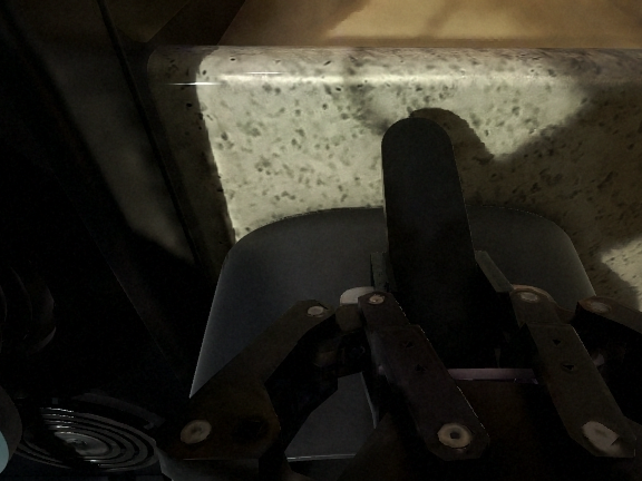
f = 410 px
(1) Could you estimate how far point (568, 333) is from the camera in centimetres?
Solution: The camera is 9.3 cm from point (568, 333).
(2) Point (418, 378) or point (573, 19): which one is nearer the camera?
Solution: I'd say point (418, 378).
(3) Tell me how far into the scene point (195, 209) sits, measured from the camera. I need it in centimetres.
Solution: Close to 26.9 cm.
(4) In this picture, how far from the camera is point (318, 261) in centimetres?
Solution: It's about 23.0 cm away.
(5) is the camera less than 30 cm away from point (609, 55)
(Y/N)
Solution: Y.
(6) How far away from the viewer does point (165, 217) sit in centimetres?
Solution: 23.3 cm.
